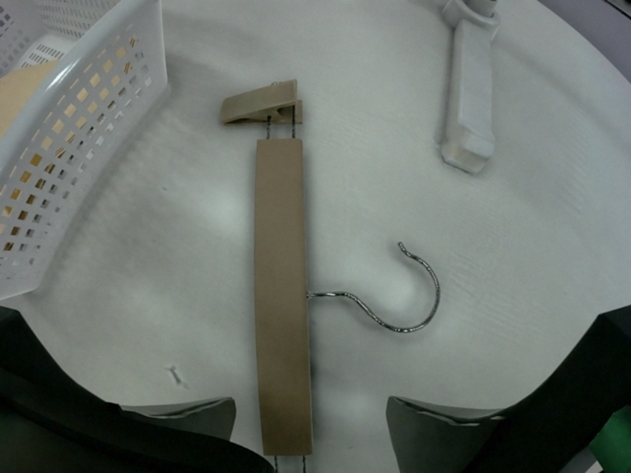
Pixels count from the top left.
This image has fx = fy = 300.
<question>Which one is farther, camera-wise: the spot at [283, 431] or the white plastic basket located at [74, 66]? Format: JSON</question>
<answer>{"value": "spot at [283, 431]"}</answer>
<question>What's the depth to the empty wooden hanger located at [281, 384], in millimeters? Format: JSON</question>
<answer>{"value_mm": 148}</answer>
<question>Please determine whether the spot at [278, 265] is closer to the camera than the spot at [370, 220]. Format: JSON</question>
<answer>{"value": true}</answer>
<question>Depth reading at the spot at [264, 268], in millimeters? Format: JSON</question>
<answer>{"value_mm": 161}</answer>
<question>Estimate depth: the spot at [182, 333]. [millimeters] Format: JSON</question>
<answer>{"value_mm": 166}</answer>
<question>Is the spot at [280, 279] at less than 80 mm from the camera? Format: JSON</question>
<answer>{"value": false}</answer>
